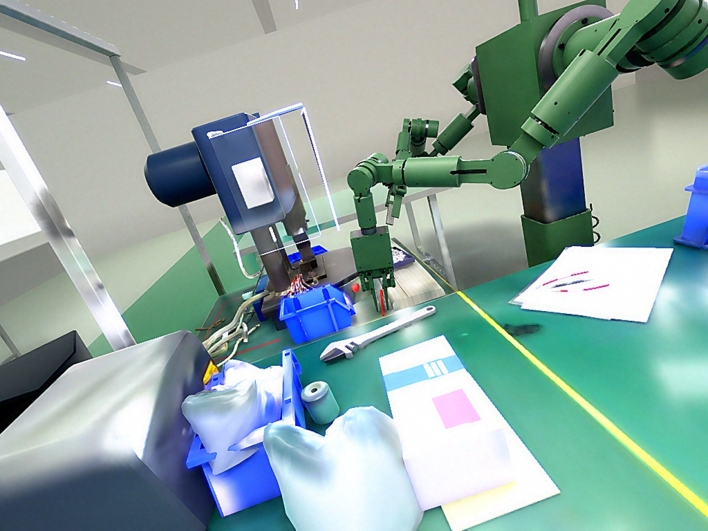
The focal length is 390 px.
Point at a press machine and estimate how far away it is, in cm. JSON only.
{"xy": [250, 171], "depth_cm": 94.5}
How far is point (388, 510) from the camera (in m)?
0.422
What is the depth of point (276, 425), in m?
0.501
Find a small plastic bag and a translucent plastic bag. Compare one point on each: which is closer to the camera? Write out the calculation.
Small plastic bag: at (235, 416), depth ~ 53.9 cm
Translucent plastic bag: at (366, 440), depth ~ 42.4 cm
Compare the depths: 42.4 < 53.9
Closer to the camera: translucent plastic bag
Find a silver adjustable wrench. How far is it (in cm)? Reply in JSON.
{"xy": [343, 350], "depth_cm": 87.9}
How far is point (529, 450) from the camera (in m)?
0.528
